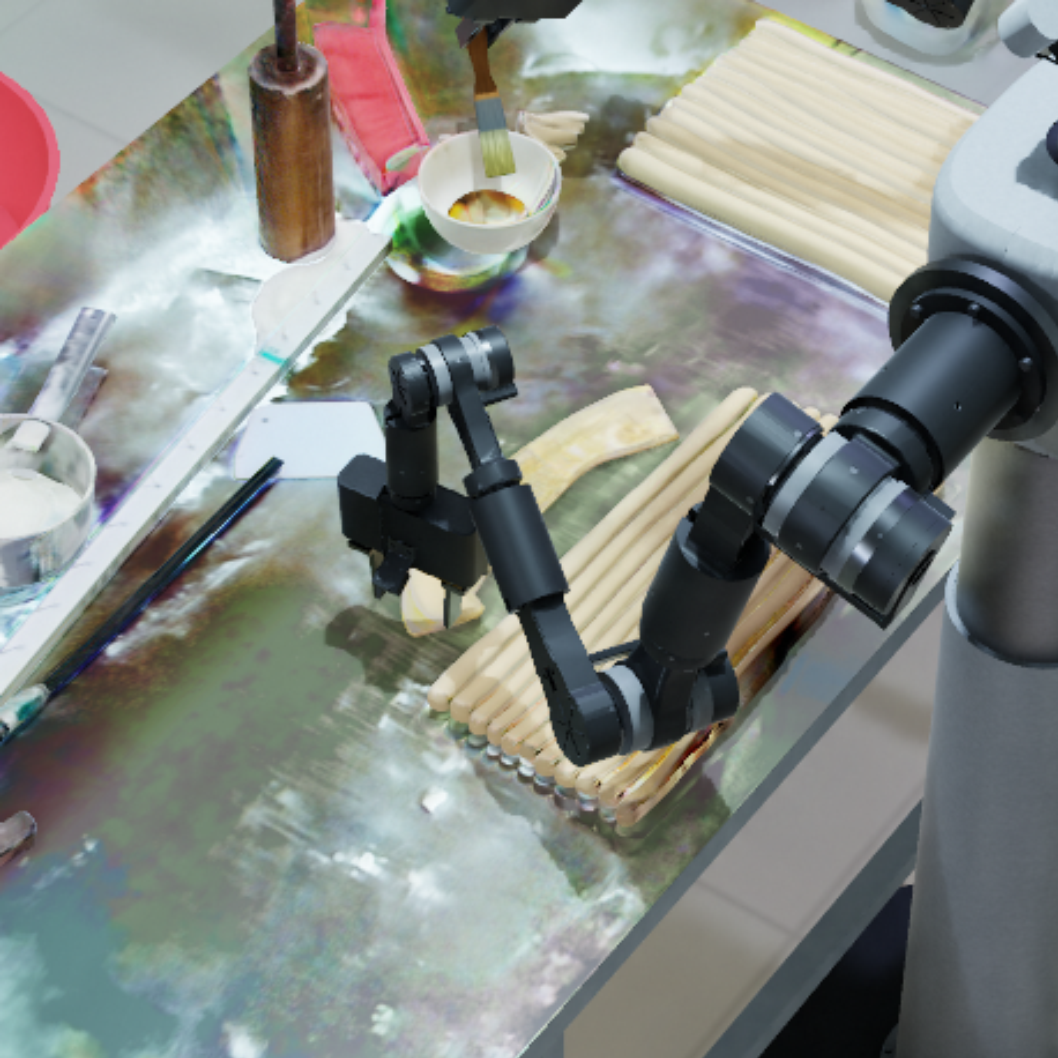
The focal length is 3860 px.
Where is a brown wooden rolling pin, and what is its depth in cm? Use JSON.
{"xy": [296, 123], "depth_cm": 390.0}
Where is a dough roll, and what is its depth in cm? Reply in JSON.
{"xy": [825, 88], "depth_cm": 422.2}
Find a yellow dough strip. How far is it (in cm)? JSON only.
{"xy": [583, 430], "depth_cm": 388.1}
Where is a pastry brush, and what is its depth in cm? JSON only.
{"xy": [483, 102], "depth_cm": 401.7}
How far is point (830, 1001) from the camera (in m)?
4.345
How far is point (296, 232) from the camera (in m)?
4.004
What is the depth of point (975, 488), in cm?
354.9
